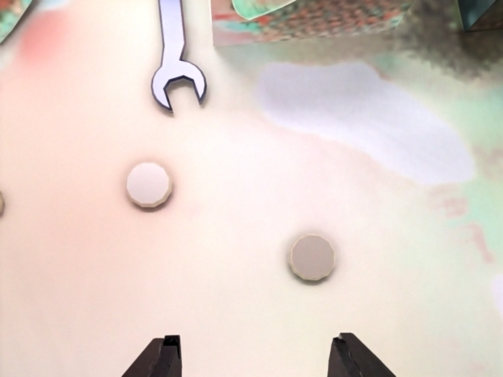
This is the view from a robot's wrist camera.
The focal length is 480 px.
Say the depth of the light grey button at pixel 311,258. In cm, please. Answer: 16 centimeters
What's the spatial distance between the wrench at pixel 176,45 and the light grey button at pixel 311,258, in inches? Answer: 4 inches
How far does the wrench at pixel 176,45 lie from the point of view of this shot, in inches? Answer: 7 inches
